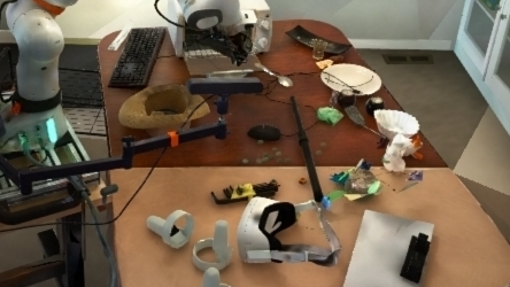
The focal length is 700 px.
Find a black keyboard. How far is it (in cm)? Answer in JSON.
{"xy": [144, 62], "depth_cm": 259.4}
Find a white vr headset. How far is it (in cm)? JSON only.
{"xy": [257, 222], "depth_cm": 177.4}
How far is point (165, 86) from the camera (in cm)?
230.7
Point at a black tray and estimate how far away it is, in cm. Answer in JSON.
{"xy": [304, 38], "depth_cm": 285.4}
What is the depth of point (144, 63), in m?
2.58
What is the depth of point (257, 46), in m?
2.70
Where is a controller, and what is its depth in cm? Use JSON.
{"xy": [160, 225], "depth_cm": 181.4}
